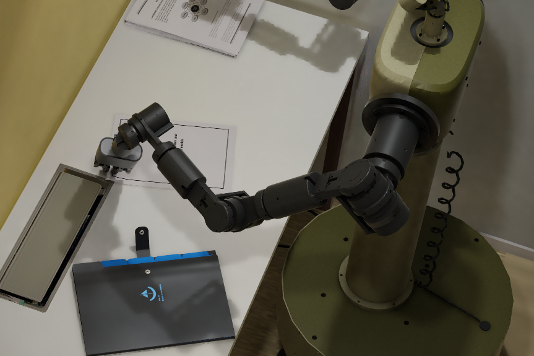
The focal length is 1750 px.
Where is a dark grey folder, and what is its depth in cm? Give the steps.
Pixel: (182, 299)
Opposite edges: (76, 296), (222, 278)
Apparent span = sqrt((222 - 76)^2 + (296 - 278)^2) = 147 px
Real span ≈ 33.3 cm
Distance from the camera = focal length * real span / apparent span = 1750 * 33.3 / 147 = 396.4 cm
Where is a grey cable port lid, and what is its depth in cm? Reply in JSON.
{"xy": [54, 230], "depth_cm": 402.2}
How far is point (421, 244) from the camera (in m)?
4.516
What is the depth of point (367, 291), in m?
4.349
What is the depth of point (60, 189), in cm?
409.5
